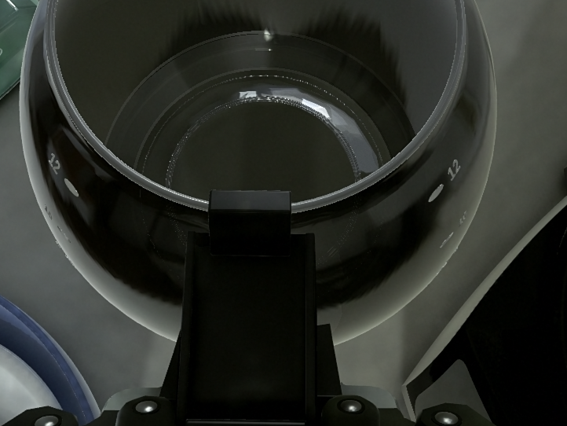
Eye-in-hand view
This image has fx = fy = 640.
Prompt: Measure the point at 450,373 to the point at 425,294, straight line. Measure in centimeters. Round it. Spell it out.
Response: Five centimetres.

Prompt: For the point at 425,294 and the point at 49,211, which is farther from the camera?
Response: The point at 425,294.

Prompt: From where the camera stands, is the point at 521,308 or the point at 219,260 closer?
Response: The point at 219,260.

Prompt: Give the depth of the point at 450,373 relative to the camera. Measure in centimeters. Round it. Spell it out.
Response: Twenty-three centimetres.

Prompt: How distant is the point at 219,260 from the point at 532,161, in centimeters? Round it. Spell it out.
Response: Twenty centimetres.

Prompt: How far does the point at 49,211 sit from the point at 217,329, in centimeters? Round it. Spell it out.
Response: Seven centimetres.

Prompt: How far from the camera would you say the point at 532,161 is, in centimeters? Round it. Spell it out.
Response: Twenty-nine centimetres.

